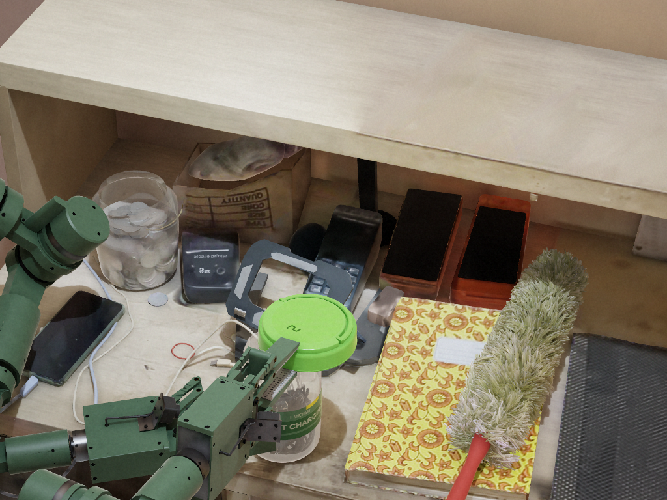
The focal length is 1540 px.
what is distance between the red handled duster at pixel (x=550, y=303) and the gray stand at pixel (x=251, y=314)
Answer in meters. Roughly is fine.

0.4m

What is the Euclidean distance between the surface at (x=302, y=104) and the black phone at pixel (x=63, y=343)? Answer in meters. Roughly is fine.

0.4m

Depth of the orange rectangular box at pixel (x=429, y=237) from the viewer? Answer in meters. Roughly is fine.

2.1m

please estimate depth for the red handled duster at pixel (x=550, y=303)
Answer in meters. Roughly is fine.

1.9m

